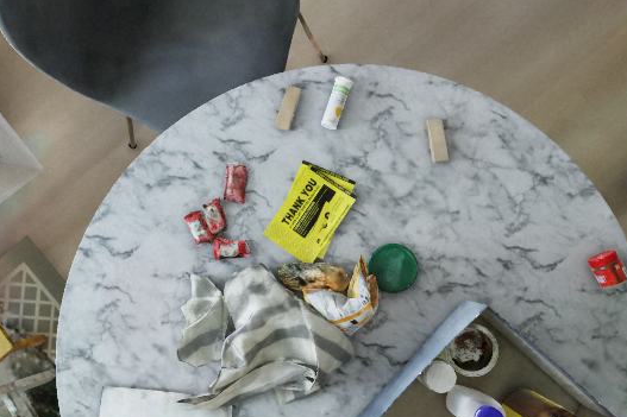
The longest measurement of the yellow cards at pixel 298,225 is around fifteen centimetres.
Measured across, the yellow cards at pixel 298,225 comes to ten centimetres.
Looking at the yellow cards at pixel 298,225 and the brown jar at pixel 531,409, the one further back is the yellow cards.
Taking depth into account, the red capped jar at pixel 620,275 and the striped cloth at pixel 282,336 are fifty-six centimetres apart.
